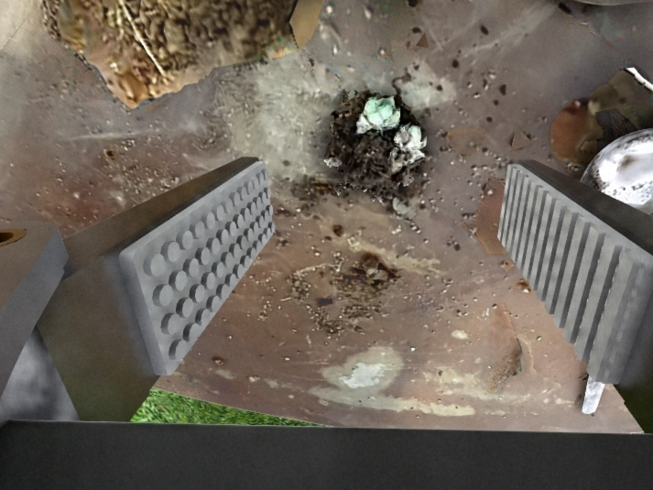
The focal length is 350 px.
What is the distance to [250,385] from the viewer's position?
0.28 meters

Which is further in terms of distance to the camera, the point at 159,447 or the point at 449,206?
the point at 449,206

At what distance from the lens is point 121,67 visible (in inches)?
7.07

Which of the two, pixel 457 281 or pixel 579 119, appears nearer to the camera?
pixel 579 119

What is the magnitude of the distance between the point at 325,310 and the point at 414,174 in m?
0.11

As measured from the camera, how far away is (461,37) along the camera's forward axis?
0.475ft

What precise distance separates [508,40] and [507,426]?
10.98 inches

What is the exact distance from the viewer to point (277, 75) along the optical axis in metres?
0.17

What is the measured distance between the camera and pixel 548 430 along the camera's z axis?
0.27 metres

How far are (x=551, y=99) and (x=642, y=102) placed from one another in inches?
1.64

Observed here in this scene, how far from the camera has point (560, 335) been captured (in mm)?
217

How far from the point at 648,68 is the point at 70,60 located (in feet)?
0.90

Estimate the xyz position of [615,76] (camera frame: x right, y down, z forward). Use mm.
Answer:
(137, -80, 140)

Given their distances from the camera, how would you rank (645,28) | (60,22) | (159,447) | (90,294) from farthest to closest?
1. (60,22)
2. (645,28)
3. (90,294)
4. (159,447)

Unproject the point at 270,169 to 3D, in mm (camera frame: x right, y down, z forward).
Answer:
(-27, -41, 191)

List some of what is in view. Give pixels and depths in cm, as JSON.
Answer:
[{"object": "small succulent cutting", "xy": [378, 120], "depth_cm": 15.2}]

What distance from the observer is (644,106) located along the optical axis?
0.14 meters

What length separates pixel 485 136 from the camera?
16.3cm
